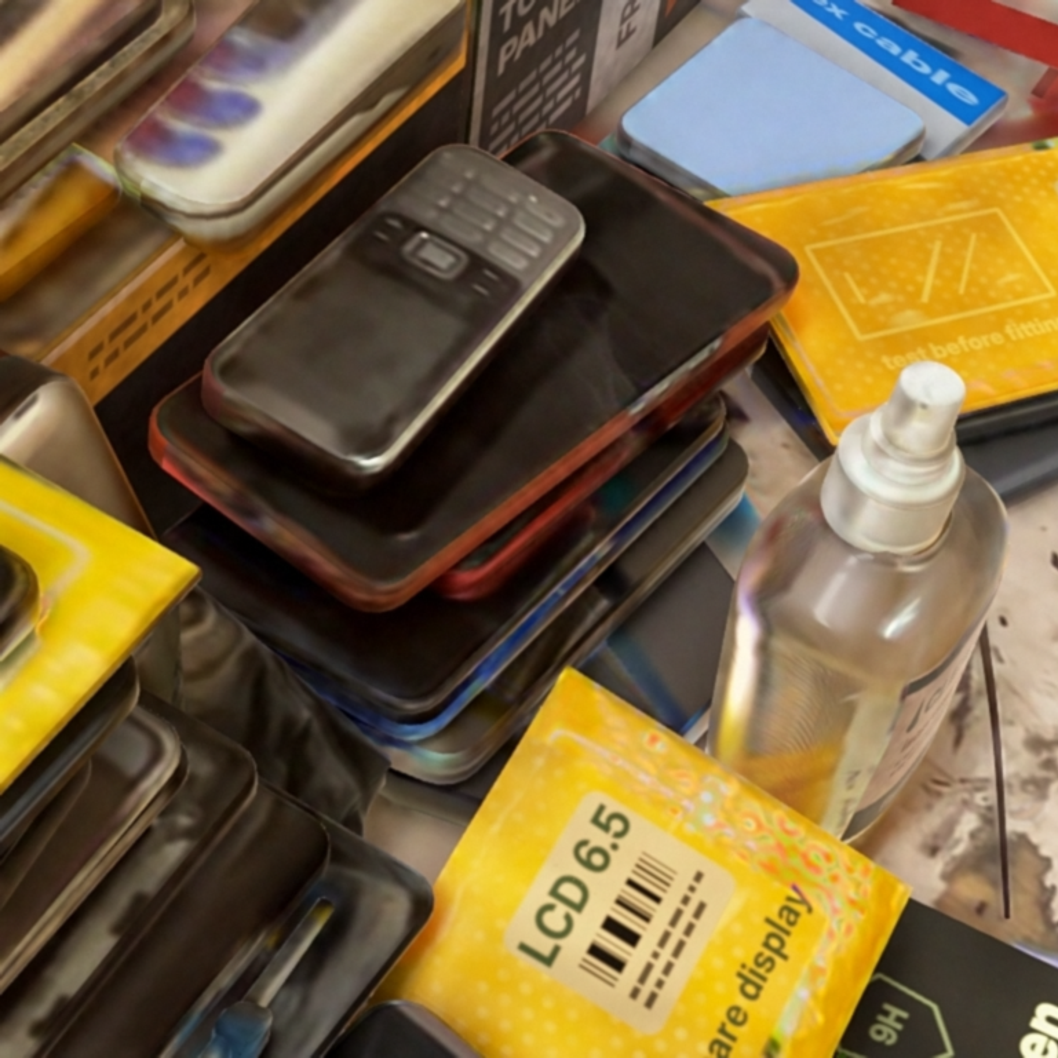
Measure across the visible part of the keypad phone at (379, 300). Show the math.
Physical size ≈ 4.8 cm
Opposite edges: (322, 251), (473, 380)
Apparent size = sqrt((473 - 322)^2 + (380 - 251)^2) = 199 px
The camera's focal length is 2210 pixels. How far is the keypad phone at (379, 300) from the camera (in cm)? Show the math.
Distance = focal length * physical size / apparent size = 2210 * 4.8 / 199 = 53.3 cm
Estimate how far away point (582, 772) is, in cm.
46.7
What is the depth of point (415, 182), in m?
0.536
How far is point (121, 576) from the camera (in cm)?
37.1
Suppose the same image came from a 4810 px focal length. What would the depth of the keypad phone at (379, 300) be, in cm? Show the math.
Distance = focal length * physical size / apparent size = 4810 * 4.8 / 199 = 116.0 cm
